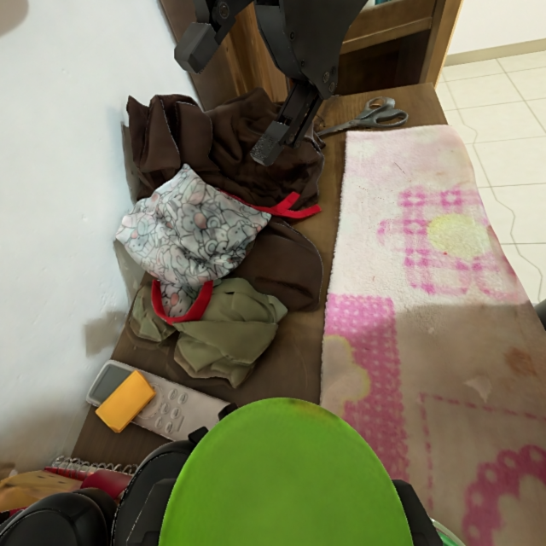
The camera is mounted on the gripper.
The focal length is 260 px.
pixel 461,272 depth estimate - 28.0 cm.
the grey scissors @ 379,115 depth from viewpoint - 44.0 cm.
the patterned cloth @ 190,256 depth from viewpoint - 29.2 cm.
